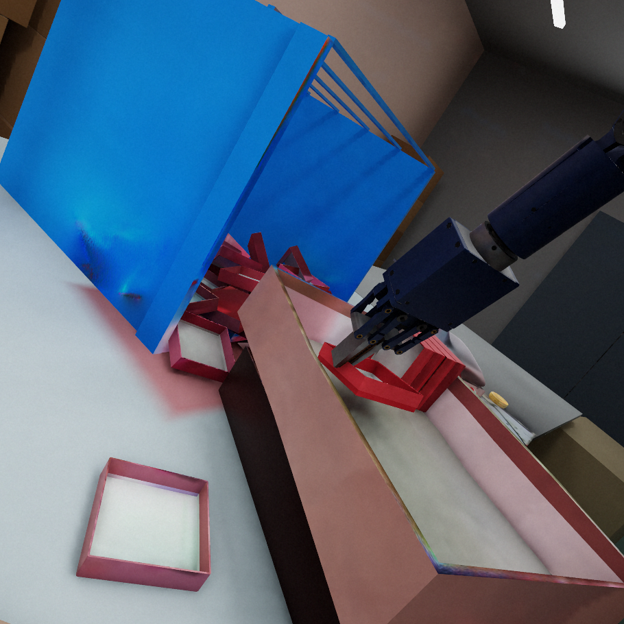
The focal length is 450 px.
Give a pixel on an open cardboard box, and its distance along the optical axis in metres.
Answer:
[369,484], 0.293 metres

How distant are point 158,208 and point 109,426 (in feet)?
0.93

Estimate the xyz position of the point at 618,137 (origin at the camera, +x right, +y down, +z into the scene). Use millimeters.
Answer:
(215, -122, 307)

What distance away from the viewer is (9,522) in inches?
12.33

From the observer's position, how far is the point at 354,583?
0.899 ft

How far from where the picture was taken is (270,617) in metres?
0.36

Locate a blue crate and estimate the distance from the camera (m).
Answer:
(121, 133), 0.607 m

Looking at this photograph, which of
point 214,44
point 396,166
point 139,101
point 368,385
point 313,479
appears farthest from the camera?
point 396,166

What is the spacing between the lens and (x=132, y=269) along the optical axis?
1.974ft

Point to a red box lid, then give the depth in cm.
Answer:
(389,393), 46.8 cm

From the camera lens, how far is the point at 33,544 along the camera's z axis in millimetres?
310

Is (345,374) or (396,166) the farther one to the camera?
(396,166)

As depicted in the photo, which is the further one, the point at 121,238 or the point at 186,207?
the point at 121,238

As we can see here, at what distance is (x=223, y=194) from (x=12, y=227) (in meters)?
0.35

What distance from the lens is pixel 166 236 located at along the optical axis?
572mm

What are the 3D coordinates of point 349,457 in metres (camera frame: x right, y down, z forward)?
(0.027, 0.103, 0.317)

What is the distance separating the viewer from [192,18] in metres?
0.55

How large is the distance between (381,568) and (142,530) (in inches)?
7.98

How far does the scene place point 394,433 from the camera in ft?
1.74

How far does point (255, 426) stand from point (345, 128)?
0.77 meters
